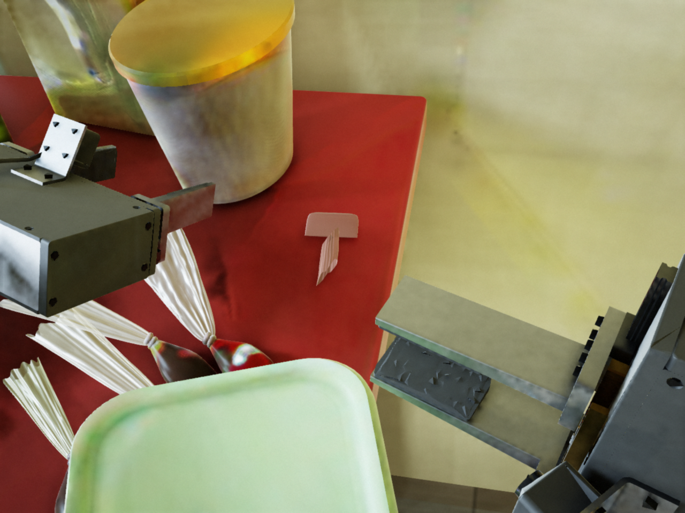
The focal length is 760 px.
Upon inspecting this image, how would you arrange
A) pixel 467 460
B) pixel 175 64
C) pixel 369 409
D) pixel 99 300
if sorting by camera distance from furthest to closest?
1. pixel 467 460
2. pixel 99 300
3. pixel 175 64
4. pixel 369 409

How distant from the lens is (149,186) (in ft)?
2.08

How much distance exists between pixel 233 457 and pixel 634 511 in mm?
172

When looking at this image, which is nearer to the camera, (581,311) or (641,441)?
(641,441)

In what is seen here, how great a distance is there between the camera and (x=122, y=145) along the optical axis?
2.203ft

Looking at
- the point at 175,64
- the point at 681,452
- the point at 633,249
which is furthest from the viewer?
the point at 633,249

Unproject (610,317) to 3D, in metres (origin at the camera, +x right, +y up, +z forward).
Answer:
(0.092, -0.021, 0.259)

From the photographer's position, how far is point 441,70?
66.3cm

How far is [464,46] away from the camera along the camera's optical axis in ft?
2.10

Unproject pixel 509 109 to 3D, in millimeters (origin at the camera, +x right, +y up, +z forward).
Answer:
(151, 133, 681)

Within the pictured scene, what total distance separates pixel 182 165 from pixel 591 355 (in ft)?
1.31

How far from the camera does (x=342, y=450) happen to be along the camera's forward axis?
34.2cm

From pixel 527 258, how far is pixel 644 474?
1.935ft

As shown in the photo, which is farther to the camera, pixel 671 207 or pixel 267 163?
pixel 671 207

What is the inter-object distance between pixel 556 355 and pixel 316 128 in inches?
17.03

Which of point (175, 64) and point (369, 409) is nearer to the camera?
point (369, 409)

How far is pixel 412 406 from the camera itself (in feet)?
3.65

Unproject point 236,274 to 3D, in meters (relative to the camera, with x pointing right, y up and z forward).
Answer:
(-0.078, -0.014, 0.561)

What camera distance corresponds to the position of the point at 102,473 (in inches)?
13.54

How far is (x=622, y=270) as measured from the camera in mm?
812

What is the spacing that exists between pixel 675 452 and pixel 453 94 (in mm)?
492

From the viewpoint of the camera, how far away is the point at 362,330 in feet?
1.70

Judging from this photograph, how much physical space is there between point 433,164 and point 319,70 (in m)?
0.15
